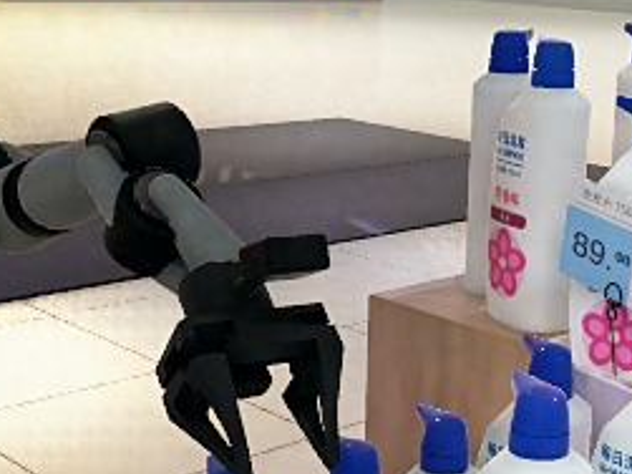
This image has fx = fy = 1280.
Q1. Based on this photo, what's the distance between the surface at column 240, row 331 and the surface at column 280, row 329 in cm?
A1. around 3 cm

Q2. Okay, the surface at column 446, row 291 versus the surface at column 434, row 452: which one's closer to the camera?
A2. the surface at column 434, row 452

Q3. Which of the surface at column 406, row 306 and the surface at column 240, row 331 is the camera farther from?
A3. the surface at column 406, row 306

Q4. How distant is the surface at column 434, row 452 from the surface at column 446, row 291 in cm?
A4. around 30 cm

Q5. Determine whether the surface at column 514, row 170 is positioned farther from the camera than the surface at column 255, row 334. (Y/N)
A5. Y

Q6. Looking at this photo, what's the depth of the surface at column 280, row 329 in cm?
A6. around 82 cm

